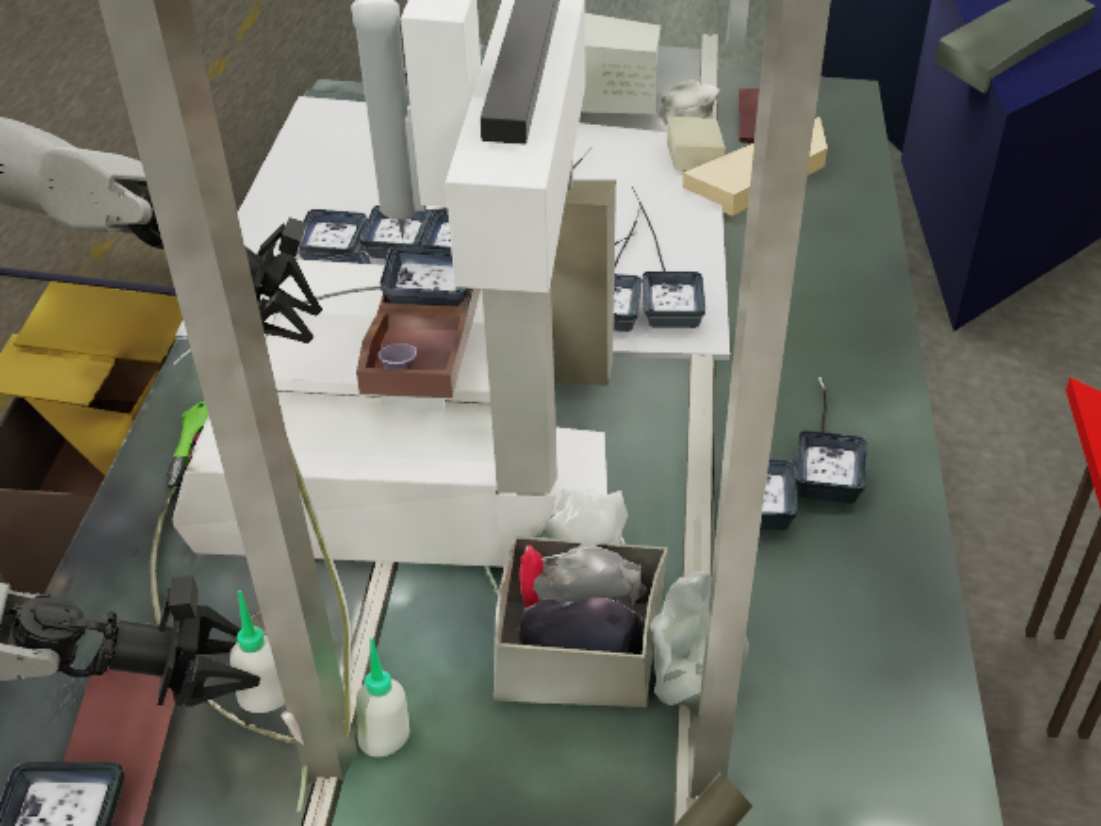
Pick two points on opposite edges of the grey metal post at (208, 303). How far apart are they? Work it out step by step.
Physical span ~ 6.3 cm
Edge pixels: (181, 311), (255, 292)
Span in the image = sqrt((255 - 181)**2 + (311 - 292)**2) = 76 px
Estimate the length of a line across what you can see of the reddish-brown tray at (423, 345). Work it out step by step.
Physical span ~ 13.6 cm
Edge pixels: (367, 331), (463, 355)
Span in the image = sqrt((463 - 367)**2 + (355 - 331)**2) = 99 px
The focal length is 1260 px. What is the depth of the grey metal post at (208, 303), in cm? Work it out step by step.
Depth = focal length * physical span / span in the image = 1260 * 6.3 / 76 = 104.4 cm
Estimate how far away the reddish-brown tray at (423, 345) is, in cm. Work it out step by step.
Depth = focal length * physical span / span in the image = 1260 * 13.6 / 99 = 173.1 cm
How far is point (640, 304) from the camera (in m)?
2.210
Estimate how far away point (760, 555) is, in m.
1.815
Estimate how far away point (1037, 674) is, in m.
2.707
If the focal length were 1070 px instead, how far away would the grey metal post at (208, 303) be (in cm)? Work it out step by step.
Depth = focal length * physical span / span in the image = 1070 * 6.3 / 76 = 88.7 cm
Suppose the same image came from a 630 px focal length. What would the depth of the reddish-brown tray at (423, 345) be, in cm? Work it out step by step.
Depth = focal length * physical span / span in the image = 630 * 13.6 / 99 = 86.5 cm
